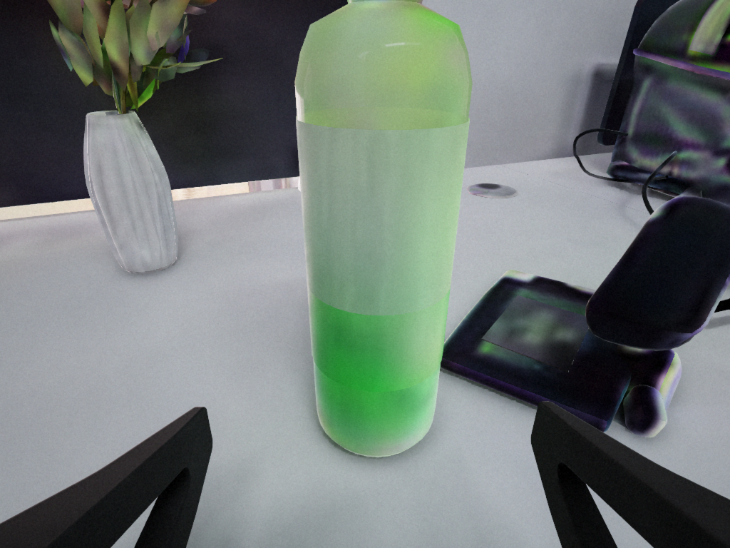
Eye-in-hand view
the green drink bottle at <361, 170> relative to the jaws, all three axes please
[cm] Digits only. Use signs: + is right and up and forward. -0.2, 5.7, 4.8
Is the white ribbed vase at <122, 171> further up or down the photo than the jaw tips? up
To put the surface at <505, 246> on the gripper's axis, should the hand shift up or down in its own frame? down
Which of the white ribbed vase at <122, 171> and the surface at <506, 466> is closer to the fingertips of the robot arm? surface at <506, 466>
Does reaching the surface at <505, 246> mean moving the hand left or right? right
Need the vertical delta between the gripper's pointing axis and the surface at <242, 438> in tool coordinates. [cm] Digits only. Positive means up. -8.0
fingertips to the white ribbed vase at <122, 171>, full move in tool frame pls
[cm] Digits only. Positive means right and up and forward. -18.6, 2.1, 24.0
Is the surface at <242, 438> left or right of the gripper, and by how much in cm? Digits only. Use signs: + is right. -6.3
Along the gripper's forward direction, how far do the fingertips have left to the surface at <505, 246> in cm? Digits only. 30.9
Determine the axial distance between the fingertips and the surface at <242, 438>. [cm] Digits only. 7.2
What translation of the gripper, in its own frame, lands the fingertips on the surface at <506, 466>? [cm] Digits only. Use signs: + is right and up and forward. 6.5, -8.1, 5.6
